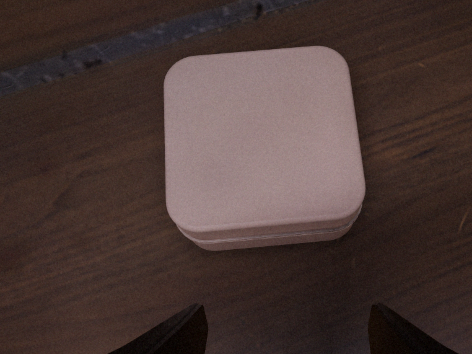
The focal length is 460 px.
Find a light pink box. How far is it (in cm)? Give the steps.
Pixel: (266, 108)
Opposite edges: (253, 50), (270, 246)
Apparent span = √((270 - 253)² + (246 - 50)²) = 197 px
True span ≈ 10.3 cm
Distance from the camera = focal length · true span / apparent span = 460 · 10.3 / 197 = 24.1 cm
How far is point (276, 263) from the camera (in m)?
0.264
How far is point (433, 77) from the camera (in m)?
0.296
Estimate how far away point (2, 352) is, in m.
0.251
